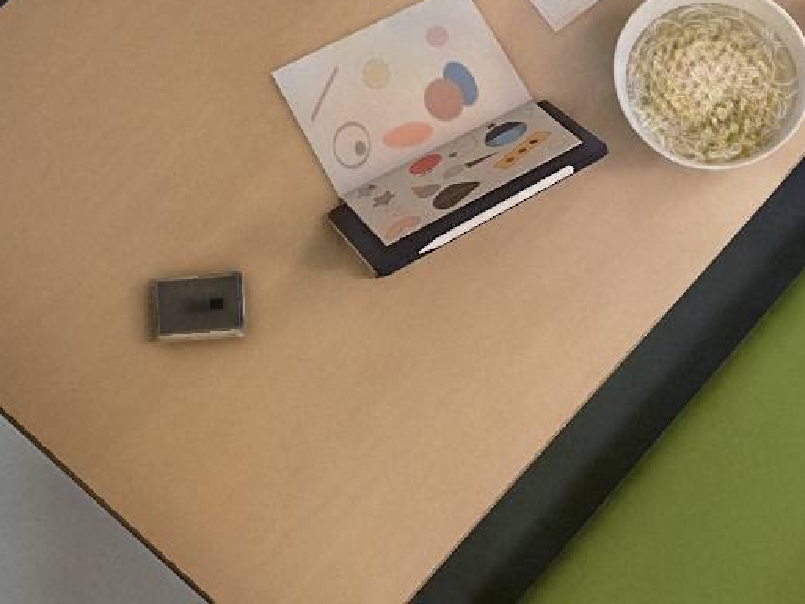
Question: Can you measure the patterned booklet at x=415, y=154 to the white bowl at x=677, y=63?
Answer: 0.28 metres

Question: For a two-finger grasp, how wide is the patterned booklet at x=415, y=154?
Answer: 0.22 metres

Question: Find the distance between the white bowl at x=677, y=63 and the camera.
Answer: 2.40 metres

